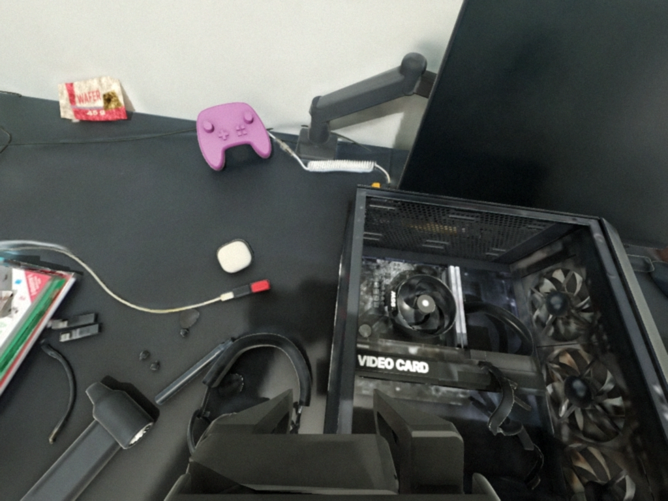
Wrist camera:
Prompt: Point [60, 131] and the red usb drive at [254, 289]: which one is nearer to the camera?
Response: The red usb drive at [254, 289] is closer to the camera.

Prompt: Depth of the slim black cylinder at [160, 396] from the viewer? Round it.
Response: The camera is 38 centimeters from the slim black cylinder at [160, 396].

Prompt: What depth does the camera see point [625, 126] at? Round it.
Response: 35 centimeters or so.

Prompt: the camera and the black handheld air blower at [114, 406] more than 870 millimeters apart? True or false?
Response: false

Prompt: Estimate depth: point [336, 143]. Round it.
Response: Close to 62 centimeters.

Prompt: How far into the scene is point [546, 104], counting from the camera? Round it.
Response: Approximately 33 centimeters.

